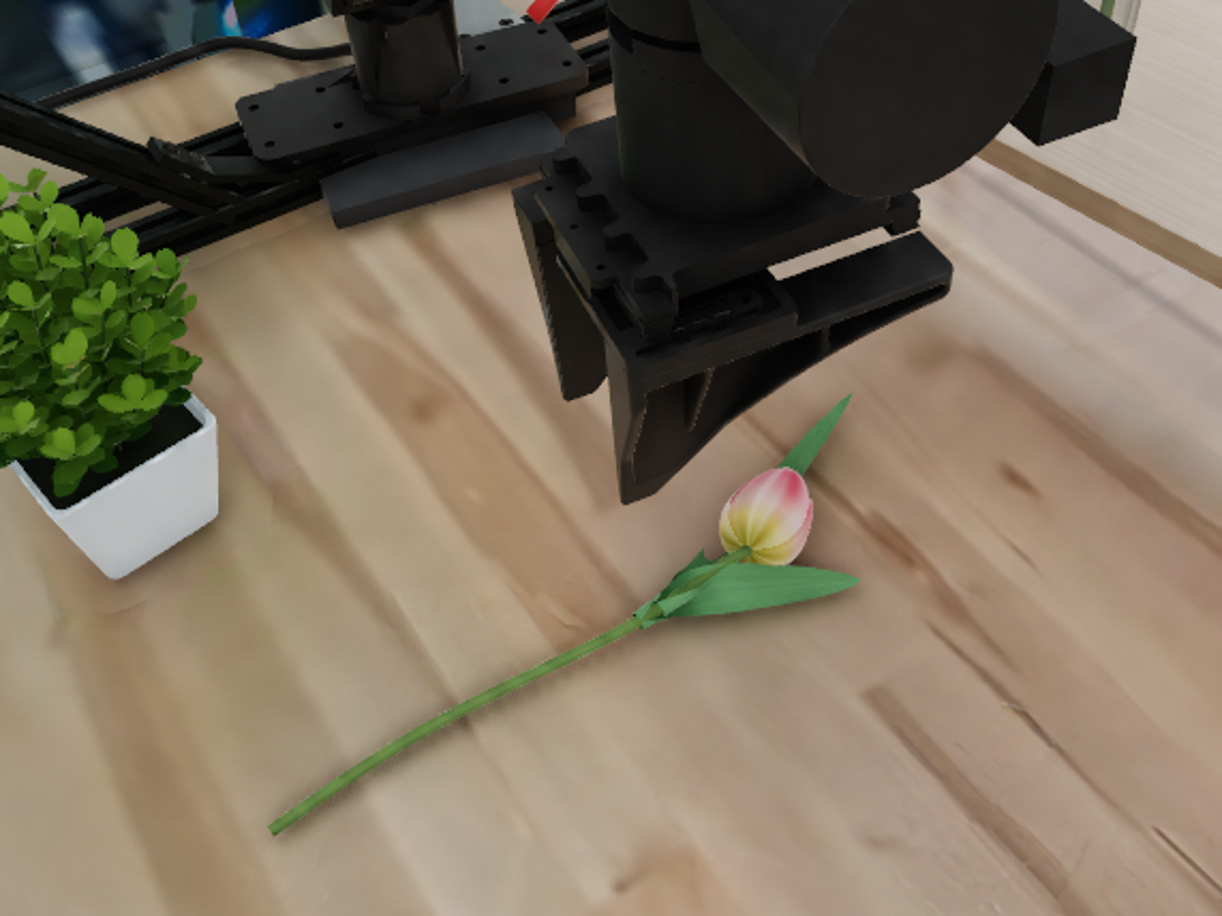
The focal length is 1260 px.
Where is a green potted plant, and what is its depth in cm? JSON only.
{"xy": [114, 362], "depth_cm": 48.3}
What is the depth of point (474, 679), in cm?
50.0
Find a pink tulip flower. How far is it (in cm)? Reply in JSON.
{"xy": [784, 508], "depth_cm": 50.8}
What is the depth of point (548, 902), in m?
0.438
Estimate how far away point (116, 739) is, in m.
0.491
